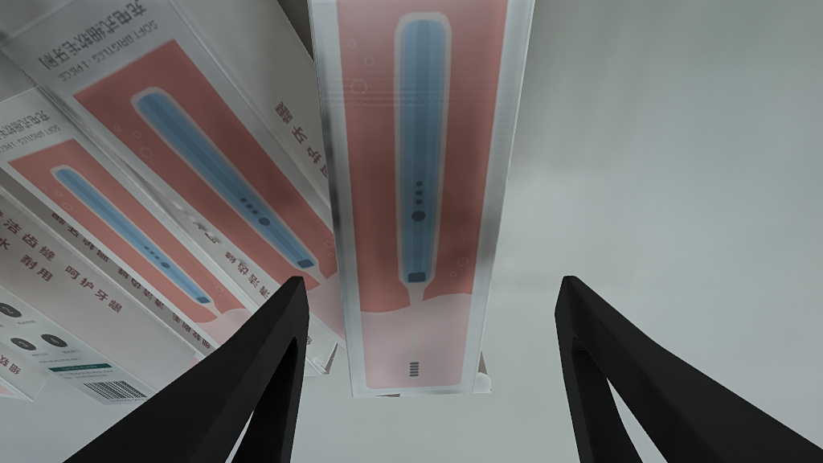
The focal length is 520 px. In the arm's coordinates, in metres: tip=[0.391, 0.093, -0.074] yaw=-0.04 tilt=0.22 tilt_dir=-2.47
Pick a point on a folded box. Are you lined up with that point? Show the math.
Folded box: pixel (398, 219)
Where the gripper would land: (443, 227)
Gap right in the picture: about -0.012 m
Gap up in the picture: about 0.004 m
Picture right, in the arm's axes = (cos(yaw), sin(yaw)) = (cos(-0.04), sin(-0.04)) = (0.999, -0.040)
Picture up, in the arm's axes = (-sin(yaw), cos(yaw)) = (0.040, 0.999)
Move = gap right * picture right + gap up * picture up = -0.012 * (0.999, -0.040) + 0.004 * (0.040, 0.999) = (-0.012, 0.004) m
New position = tip + move = (0.391, 0.093) + (-0.012, 0.004) = (0.379, 0.097) m
Distance to move = sqrt((-0.012)^2 + 0.004^2) = 0.013 m
Lined up (within 0.02 m)? 0.013 < 0.02, so yes
